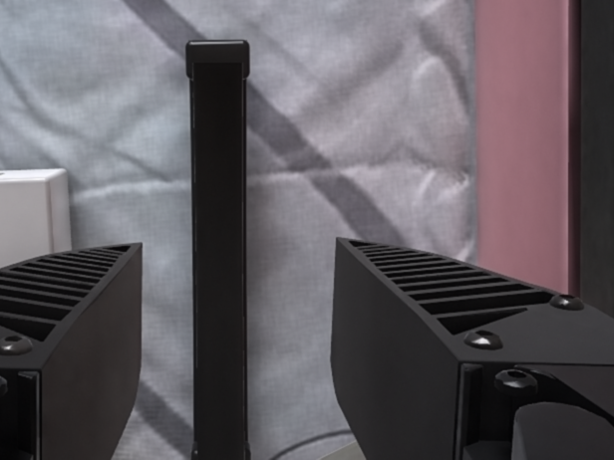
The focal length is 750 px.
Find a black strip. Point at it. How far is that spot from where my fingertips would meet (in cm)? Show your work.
Where the fingertips would meet: pixel (237, 312), depth ≈ 13.5 cm
Black strip: pixel (217, 212), depth ≈ 17.4 cm
Forward = object depth - fingertip depth = 17.4 - 13.5 = 3.9 cm
Right of the fingertips ≈ -0.4 cm
Down from the fingertips ≈ -1.6 cm
Distance = √(forward² + right² + down²) = √(3.9² + (-0.4)² + (-1.6)²) = 4.2 cm
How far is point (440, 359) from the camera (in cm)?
7.8
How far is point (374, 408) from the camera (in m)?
0.104
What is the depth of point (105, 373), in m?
0.104
